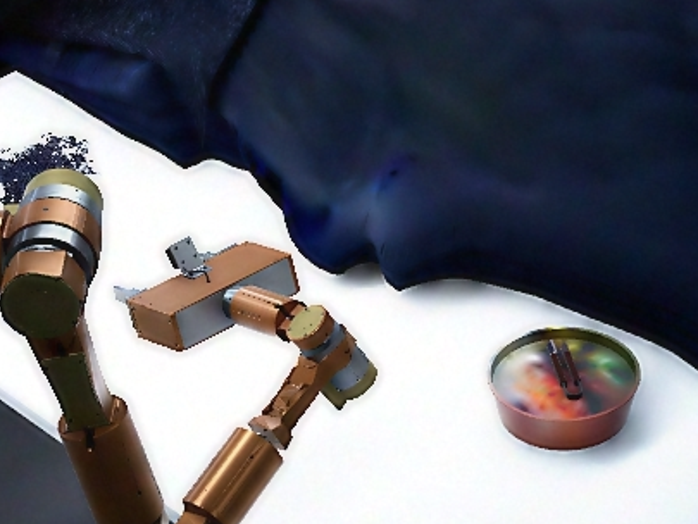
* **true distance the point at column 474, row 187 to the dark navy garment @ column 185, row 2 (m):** 0.46
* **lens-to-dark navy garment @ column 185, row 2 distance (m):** 3.71
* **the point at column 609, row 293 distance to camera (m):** 3.44
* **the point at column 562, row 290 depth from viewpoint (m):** 3.49
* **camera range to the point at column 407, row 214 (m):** 3.50
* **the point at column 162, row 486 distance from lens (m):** 3.31
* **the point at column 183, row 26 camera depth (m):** 3.70
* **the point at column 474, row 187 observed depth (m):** 3.50
